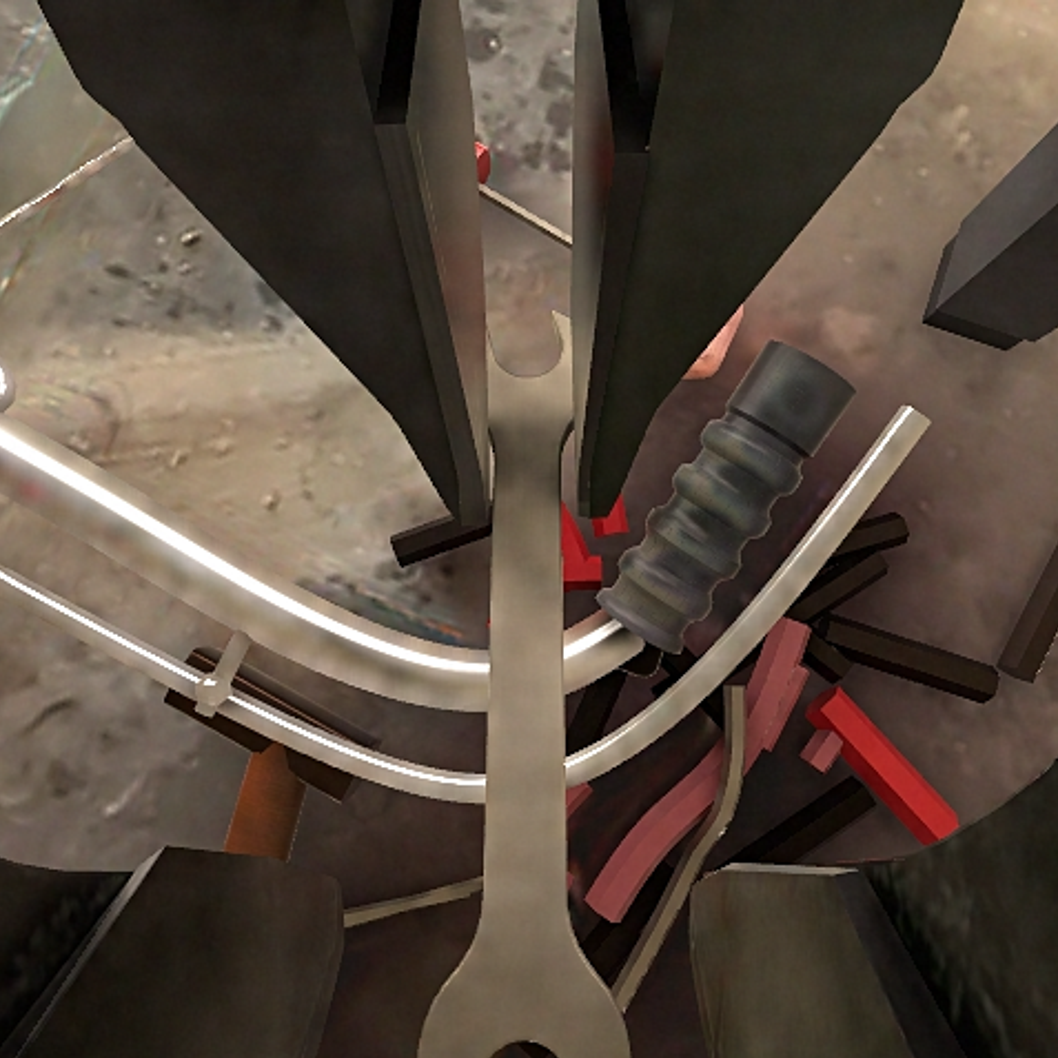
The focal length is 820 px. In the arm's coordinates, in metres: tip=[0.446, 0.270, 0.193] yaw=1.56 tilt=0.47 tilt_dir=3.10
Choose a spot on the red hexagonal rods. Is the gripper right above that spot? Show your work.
Red hexagonal rods: pixel (624, 886)
Where the gripper would land: (524, 724)
Error right in the picture ≈ 0.036 m
Error up in the picture ≈ -0.054 m
Picture right, in the arm's axes = (cos(yaw), sin(yaw)) = (cos(1.56), sin(1.56)) = (0.011, 1.000)
Picture up, in the arm's axes = (-sin(yaw), cos(yaw)) = (-1.000, 0.011)
Move = error right · picture right + error up · picture up = 0.036 · (0.011, 1.000) + (-0.054) · (-1.000, 0.011) = (0.054, 0.035) m
New position = tip + move = (0.446, 0.270) + (0.054, 0.035) = (0.500, 0.305) m
Length of the move = √(0.054² + 0.035²) = 0.064 m
Lined up (within 0.02 m)? 0.064 ≥ 0.02, so no
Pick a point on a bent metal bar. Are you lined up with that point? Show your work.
Bent metal bar: pixel (715, 817)
Where the gripper would land: (524, 724)
Error right in the picture ≈ 0.067 m
Error up in the picture ≈ -0.029 m
Picture right, in the arm's axes = (cos(yaw), sin(yaw)) = (cos(1.56), sin(1.56)) = (0.011, 1.000)
Picture up, in the arm's axes = (-sin(yaw), cos(yaw)) = (-1.000, 0.011)
Move = error right · picture right + error up · picture up = 0.067 · (0.011, 1.000) + (-0.029) · (-1.000, 0.011) = (0.030, 0.067) m
New position = tip + move = (0.446, 0.270) + (0.030, 0.067) = (0.476, 0.337) m
Length of the move = √(0.030² + 0.067²) = 0.073 m
Lined up (within 0.02 m)? 0.073 ≥ 0.02, so no
